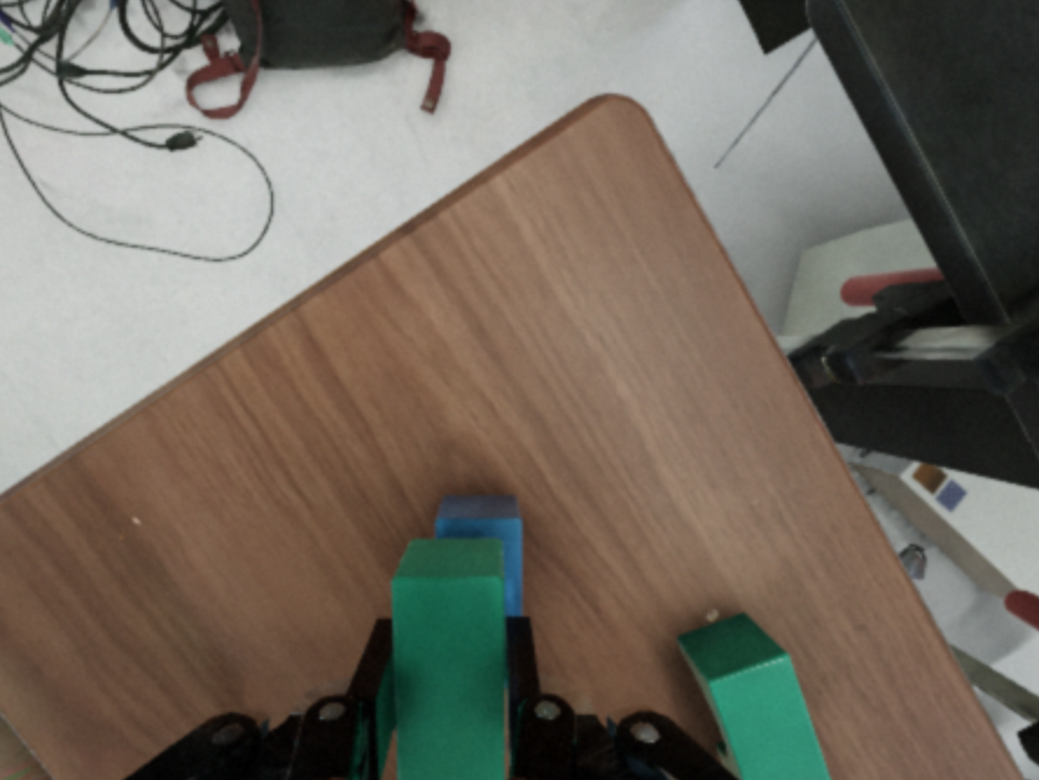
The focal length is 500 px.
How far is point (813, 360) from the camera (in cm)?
27.4
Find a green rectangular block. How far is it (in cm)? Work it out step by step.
Position in the image: (435, 755)
Endpoints: (395, 664), (504, 664)
Size in pixels = 504 - 395 = 109 px
True size: about 2.8 cm
Depth = focal length * true size / size in pixels = 500 * 2.8 / 109 = 12.8 cm
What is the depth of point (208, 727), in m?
0.099
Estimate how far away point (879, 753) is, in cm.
20.7
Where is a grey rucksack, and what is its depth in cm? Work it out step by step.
Position in the image: (311, 33)
Endpoints: (206, 57), (448, 57)
Size in pixels = 448 - 206 = 242 px
True size: about 41.4 cm
Depth = focal length * true size / size in pixels = 500 * 41.4 / 242 = 85.5 cm
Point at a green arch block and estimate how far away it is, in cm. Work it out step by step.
Position in the image: (783, 746)
Endpoints: (721, 731), (805, 701)
Size in pixels = sqrt((805 - 721)^2 + (731 - 701)^2) = 89 px
True size: about 3.0 cm
Depth = focal length * true size / size in pixels = 500 * 3.0 / 89 = 16.9 cm
